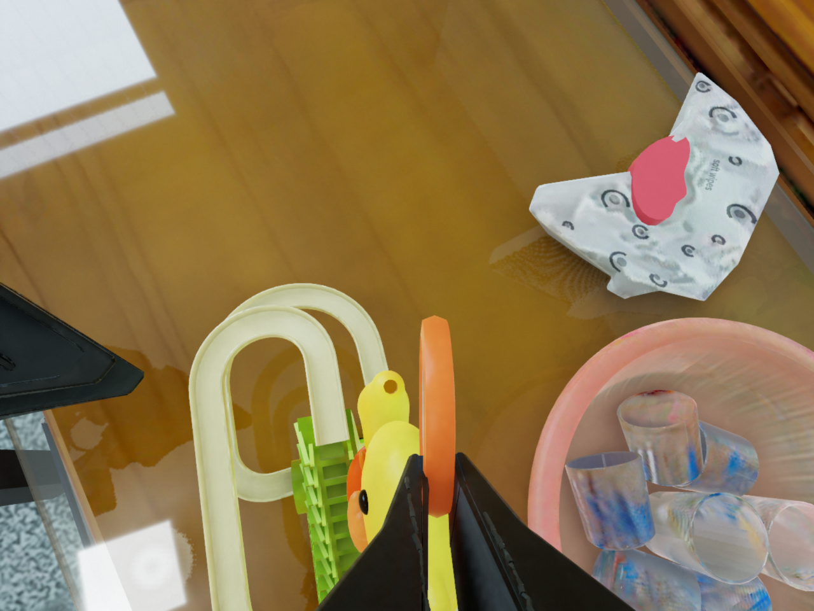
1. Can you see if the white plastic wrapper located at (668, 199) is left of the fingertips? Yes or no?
No.
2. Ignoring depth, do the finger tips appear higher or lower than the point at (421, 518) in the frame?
Higher.
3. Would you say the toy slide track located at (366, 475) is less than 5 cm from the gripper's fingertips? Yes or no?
No.
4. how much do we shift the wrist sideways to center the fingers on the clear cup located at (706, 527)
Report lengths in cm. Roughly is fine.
Right: 21 cm.
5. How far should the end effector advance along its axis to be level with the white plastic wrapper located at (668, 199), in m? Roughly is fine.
0.30 m.
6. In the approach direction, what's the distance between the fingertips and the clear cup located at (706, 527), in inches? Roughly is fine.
4 in.
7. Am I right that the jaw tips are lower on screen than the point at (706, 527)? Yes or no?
No.
